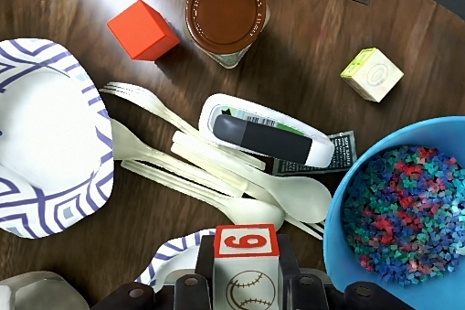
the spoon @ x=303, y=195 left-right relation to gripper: right
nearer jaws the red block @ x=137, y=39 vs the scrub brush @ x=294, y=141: scrub brush
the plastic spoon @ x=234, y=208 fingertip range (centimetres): 12.9
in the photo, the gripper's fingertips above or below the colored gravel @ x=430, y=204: below
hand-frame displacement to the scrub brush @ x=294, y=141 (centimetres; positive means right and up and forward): (3.6, 4.2, 6.9)
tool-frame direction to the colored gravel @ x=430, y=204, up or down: down
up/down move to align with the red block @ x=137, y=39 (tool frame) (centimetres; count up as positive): 11.0
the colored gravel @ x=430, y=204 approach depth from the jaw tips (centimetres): 11.5
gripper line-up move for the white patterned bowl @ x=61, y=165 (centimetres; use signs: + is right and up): (-15.1, 1.1)
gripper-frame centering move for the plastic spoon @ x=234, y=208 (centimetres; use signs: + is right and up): (-0.4, -2.7)
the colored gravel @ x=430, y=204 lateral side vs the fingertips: right
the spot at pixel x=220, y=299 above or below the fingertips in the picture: below
